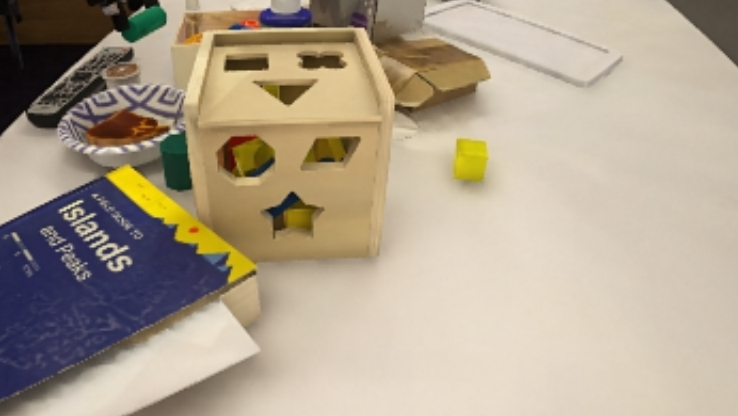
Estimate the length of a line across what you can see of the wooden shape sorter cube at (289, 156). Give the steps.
Physical span ≈ 19.6 cm
Edge pixels: (289, 27), (289, 260)
Span in pixels = 260 - 27 = 233 px
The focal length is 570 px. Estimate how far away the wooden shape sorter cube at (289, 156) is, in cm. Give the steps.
Distance from the camera = focal length * physical span / span in pixels = 570 * 19.6 / 233 = 47.9 cm
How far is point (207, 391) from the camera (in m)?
0.350
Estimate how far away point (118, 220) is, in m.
0.413
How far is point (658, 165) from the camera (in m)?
0.588
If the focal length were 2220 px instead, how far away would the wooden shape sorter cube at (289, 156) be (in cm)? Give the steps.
Distance from the camera = focal length * physical span / span in pixels = 2220 * 19.6 / 233 = 186.7 cm
